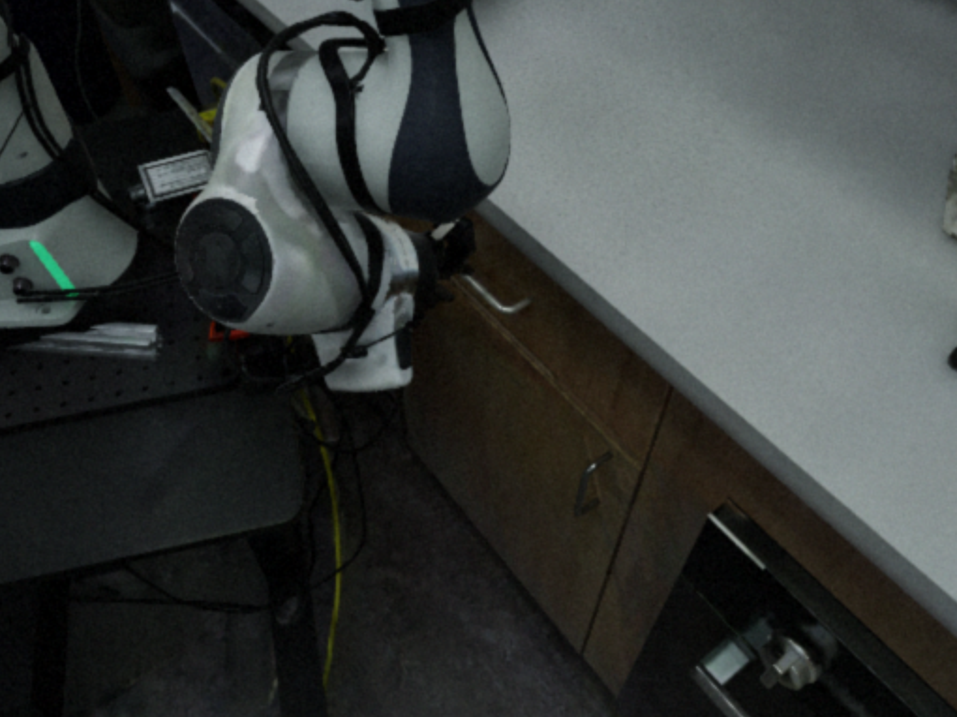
front-most of the cupboard door at (528,468), the oven knob at (804,661): oven knob
required jaw opening for the oven knob at (804,661) (millimetres): 43
